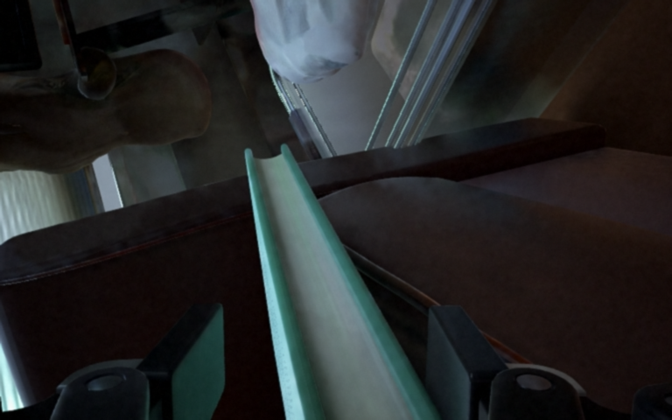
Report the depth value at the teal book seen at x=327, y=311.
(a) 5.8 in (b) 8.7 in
(a) 5.8 in

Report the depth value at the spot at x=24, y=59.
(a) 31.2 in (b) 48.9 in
(a) 31.2 in

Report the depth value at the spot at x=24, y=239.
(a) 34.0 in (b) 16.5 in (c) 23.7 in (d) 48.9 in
(b) 16.5 in

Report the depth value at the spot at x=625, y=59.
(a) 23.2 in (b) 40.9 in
(a) 23.2 in

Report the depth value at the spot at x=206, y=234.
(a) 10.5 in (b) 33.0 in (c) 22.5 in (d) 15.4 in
(d) 15.4 in

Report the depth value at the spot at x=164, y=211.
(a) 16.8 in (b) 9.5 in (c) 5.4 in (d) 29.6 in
(a) 16.8 in

